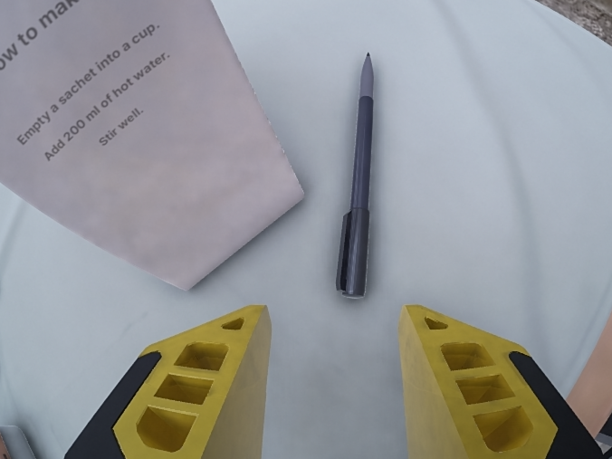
What distance lies between the white food box at (102, 120) and the tips of the gripper (centimeters)?
8.5cm
To get my fingers lined up with point (88, 363), which way and how far do I move sideways (centimeters)?
Left by 14.4cm
Which would be closer to the fingertips, the dark grey pen at (356, 221) or point (0, 291)?
The dark grey pen at (356, 221)
